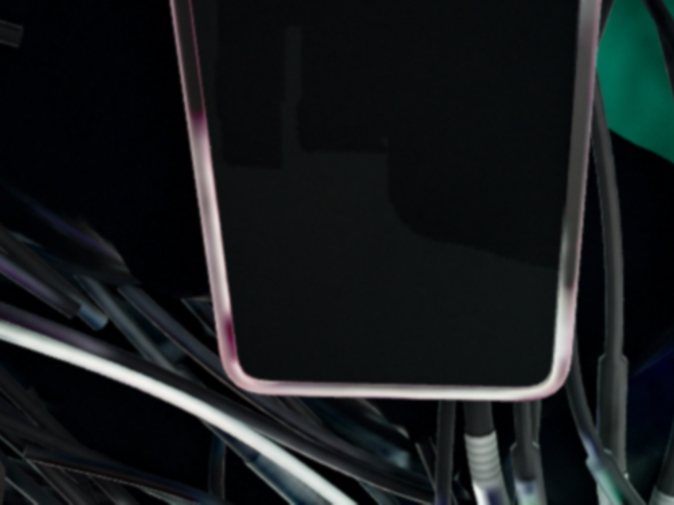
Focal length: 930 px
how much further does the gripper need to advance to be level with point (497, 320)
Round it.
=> 6 cm
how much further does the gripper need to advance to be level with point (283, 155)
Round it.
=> 7 cm
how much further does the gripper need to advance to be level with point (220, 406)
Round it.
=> 7 cm
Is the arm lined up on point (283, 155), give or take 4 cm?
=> yes
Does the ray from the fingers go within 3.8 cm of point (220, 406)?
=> no
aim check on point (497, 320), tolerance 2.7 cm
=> no
